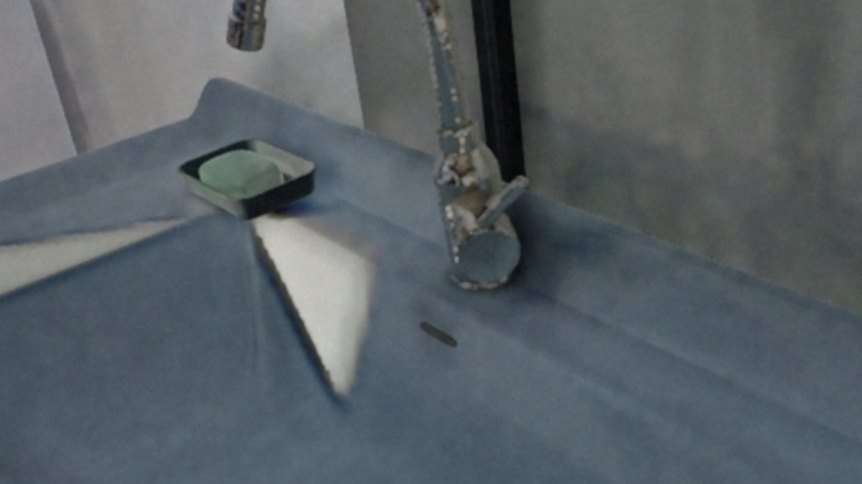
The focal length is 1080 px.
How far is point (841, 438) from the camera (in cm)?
58.1
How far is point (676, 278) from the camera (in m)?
0.68
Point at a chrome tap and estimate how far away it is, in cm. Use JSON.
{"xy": [457, 156], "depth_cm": 72.7}
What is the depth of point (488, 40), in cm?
100.6
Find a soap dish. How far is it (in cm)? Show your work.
Position in the image: (295, 188)
Opposite edges: (203, 197), (302, 157)
Apparent size = sqrt((302 - 203)^2 + (197 - 157)^2) = 107 px
True size ≈ 9.5 cm
Distance from the camera = focal length * true size / apparent size = 1080 * 9.5 / 107 = 95.9 cm
